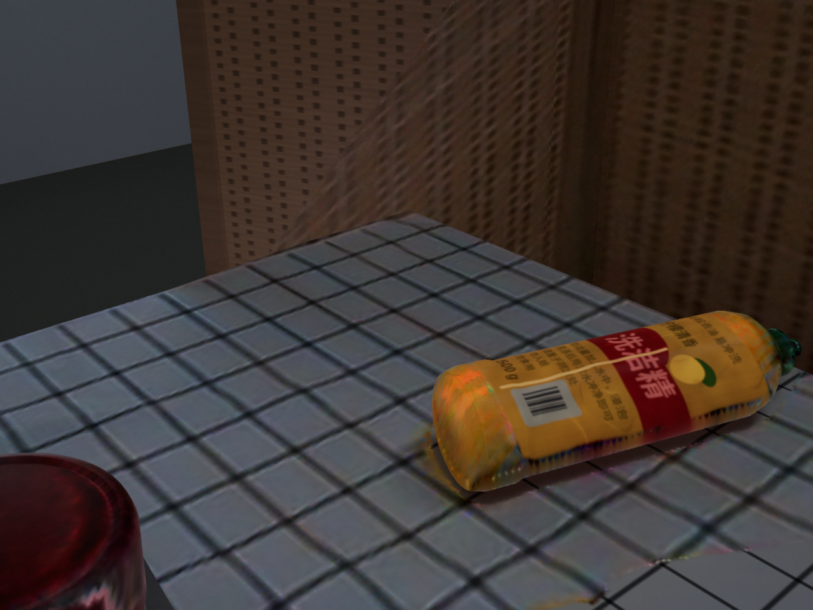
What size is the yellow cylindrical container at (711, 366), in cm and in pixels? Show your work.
True span ≈ 20.0 cm
Edges: (435, 436), (781, 360)
Apparent span = √((781 - 435)² + (436 - 360)²) = 354 px
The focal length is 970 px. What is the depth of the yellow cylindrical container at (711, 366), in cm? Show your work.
Depth = focal length × true span / apparent span = 970 × 20.0 / 354 = 54.8 cm
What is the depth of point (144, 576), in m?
0.228
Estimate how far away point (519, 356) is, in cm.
51.2
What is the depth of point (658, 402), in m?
0.510
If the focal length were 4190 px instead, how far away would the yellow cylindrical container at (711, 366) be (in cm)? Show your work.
Depth = focal length × true span / apparent span = 4190 × 20.0 / 354 = 236.7 cm
